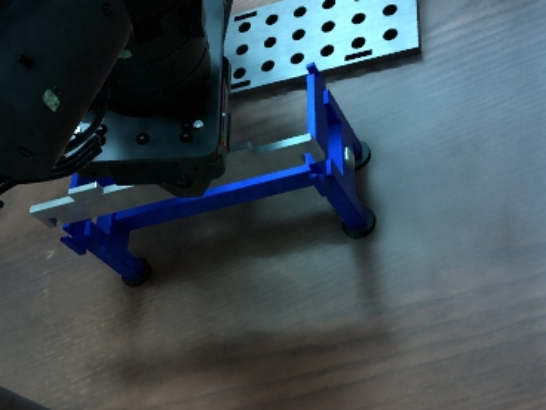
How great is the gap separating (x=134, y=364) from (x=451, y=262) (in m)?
0.21

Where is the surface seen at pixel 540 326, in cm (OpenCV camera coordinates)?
(14.2, 6.4, 41.1)

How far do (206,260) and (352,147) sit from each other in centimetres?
12.6

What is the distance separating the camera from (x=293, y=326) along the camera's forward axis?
47.5 centimetres

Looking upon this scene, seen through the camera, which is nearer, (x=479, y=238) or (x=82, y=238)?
(x=479, y=238)

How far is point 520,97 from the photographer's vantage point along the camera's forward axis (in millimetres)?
489

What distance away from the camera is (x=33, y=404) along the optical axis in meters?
0.49

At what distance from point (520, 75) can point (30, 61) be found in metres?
0.35

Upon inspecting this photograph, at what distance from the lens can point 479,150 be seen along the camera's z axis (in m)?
0.48

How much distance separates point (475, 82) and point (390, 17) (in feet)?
0.29

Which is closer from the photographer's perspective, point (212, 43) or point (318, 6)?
point (212, 43)

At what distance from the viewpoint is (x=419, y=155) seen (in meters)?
0.50

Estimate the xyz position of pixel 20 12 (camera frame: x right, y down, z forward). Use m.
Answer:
(-0.076, -0.057, 0.236)

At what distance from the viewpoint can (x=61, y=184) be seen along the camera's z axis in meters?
0.63

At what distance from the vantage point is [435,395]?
0.42 metres

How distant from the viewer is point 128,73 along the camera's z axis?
32.3 centimetres

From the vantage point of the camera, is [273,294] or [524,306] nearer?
[524,306]

